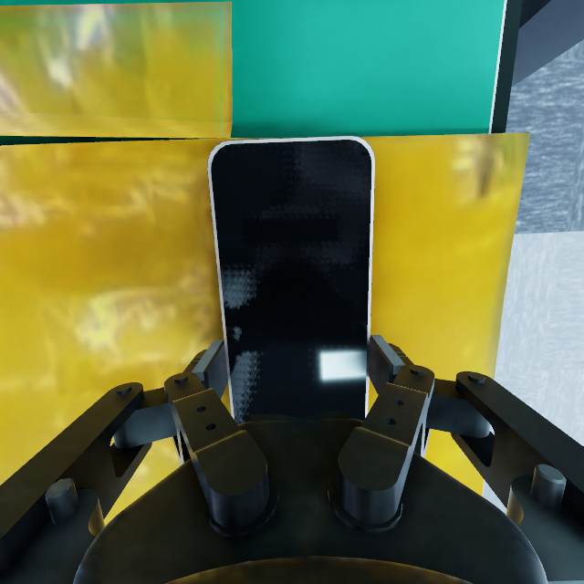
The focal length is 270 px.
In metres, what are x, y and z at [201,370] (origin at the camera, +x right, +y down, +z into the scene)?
(-0.038, 0.032, 0.113)

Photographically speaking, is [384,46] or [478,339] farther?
[478,339]

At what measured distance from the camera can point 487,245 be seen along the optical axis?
15.1cm

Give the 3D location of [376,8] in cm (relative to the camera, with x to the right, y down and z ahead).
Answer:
(4.3, -14.4, 13.8)

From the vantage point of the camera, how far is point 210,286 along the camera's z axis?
0.16 meters

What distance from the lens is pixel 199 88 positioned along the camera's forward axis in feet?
0.47

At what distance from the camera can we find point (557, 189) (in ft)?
2.86

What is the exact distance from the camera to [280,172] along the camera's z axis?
0.12m

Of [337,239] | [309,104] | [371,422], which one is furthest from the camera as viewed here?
[309,104]

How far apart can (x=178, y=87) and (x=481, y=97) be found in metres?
0.16

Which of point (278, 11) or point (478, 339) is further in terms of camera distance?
point (478, 339)

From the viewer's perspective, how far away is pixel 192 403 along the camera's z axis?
0.08 m

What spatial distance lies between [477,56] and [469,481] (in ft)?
0.84

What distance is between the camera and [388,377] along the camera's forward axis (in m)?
0.11

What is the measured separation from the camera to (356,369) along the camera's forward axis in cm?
14.1

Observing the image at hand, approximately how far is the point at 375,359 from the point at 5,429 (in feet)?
0.79

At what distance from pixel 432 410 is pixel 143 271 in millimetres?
156
